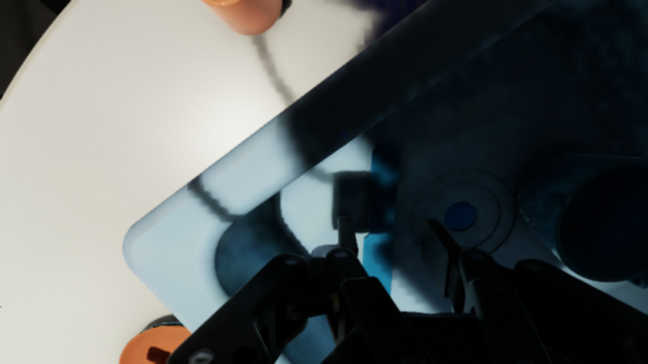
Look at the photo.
Q: Which is closest to the camera between the blue strip at pixel (380, 169) and the spot at pixel (29, 249)?
A: the blue strip at pixel (380, 169)
Q: how far away is the spot at pixel (394, 258) from the camera in this shot
A: 19.6 centimetres
Q: Not the pixel distance, the real one: how far is the blue strip at pixel (380, 169) from the spot at pixel (388, 217)?
A: 2.9 centimetres
Q: Say the depth of the spot at pixel (299, 313).
A: 11.9 centimetres
Q: Would you say the spot at pixel (87, 351) or the spot at pixel (441, 97) is farther from the camera?
A: the spot at pixel (87, 351)
